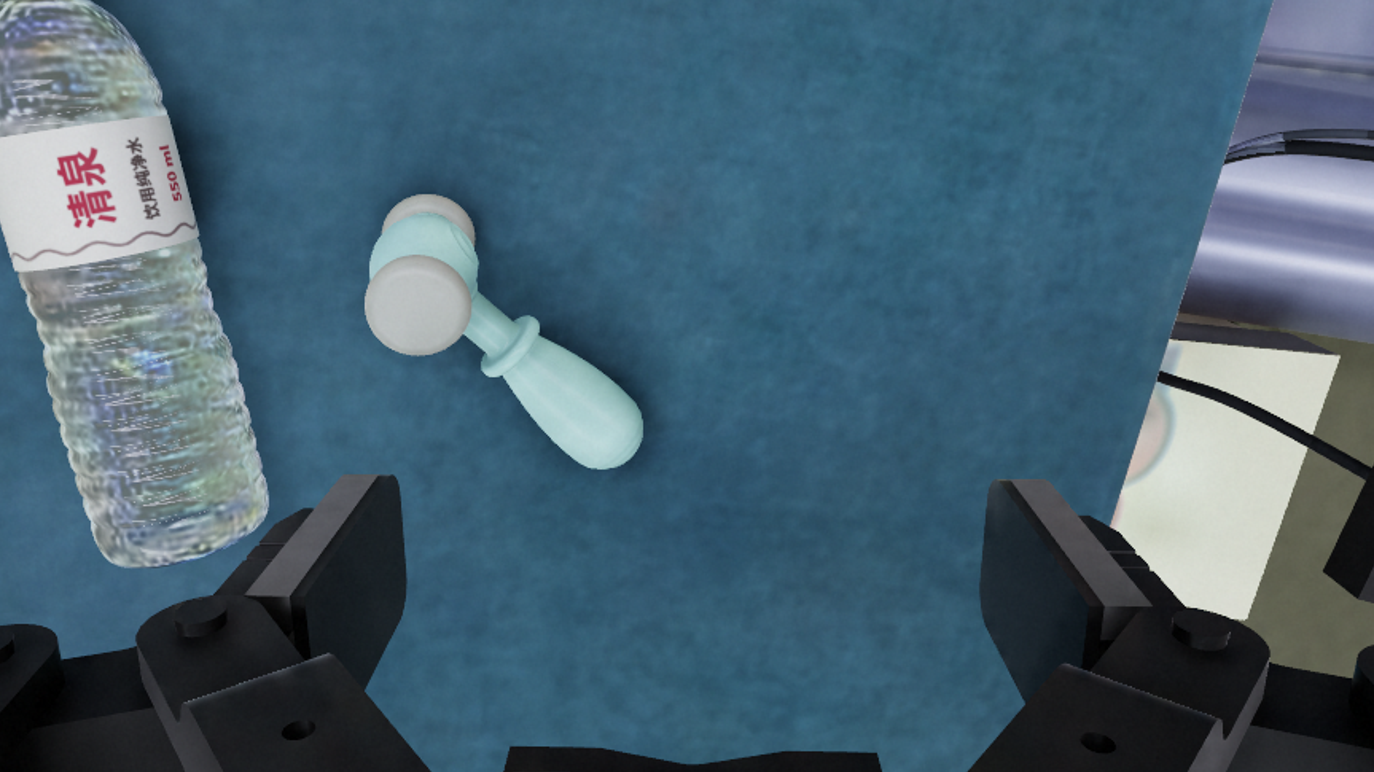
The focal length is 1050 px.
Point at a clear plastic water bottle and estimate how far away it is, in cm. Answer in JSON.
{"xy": [107, 199], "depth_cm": 35.1}
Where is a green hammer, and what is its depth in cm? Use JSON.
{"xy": [409, 285], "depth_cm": 33.3}
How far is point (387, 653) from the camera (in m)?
0.454
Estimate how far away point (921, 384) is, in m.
0.415
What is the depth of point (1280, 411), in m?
0.707
